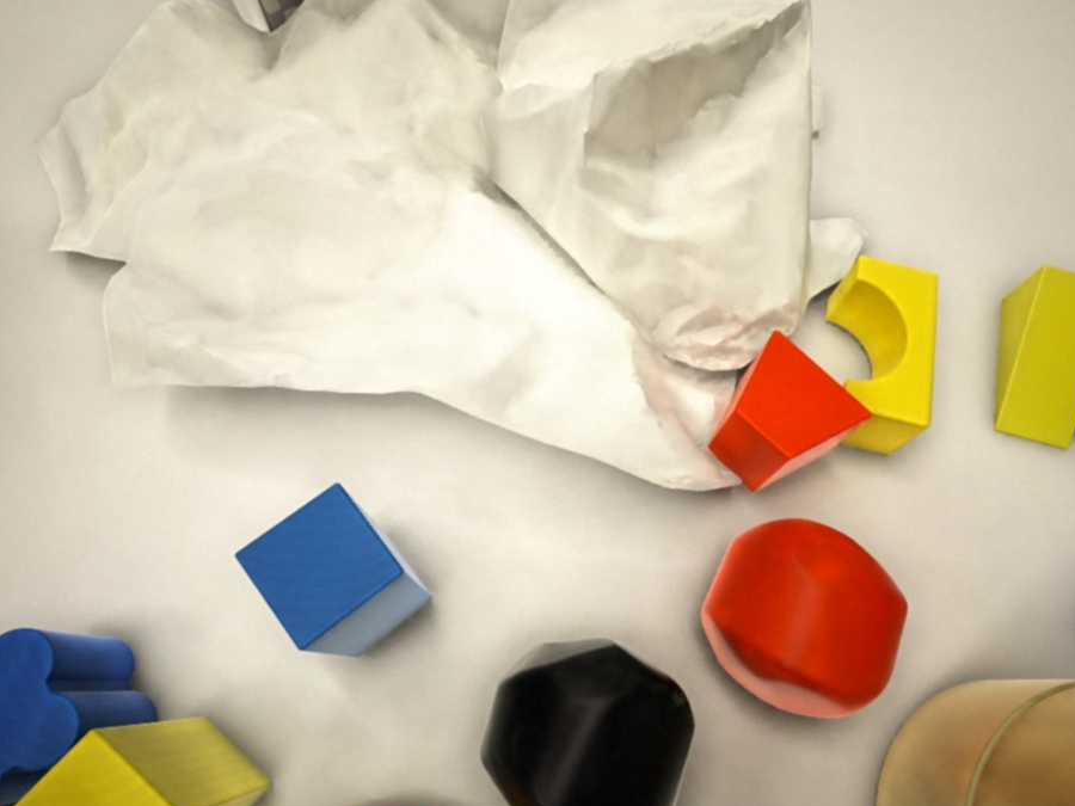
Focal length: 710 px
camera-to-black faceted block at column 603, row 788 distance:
17 centimeters.
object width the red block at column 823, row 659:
5 centimeters.
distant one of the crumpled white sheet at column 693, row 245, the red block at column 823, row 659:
The crumpled white sheet.
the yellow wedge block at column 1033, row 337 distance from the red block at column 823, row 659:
16 centimeters.
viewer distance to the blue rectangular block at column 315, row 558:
17 centimeters.
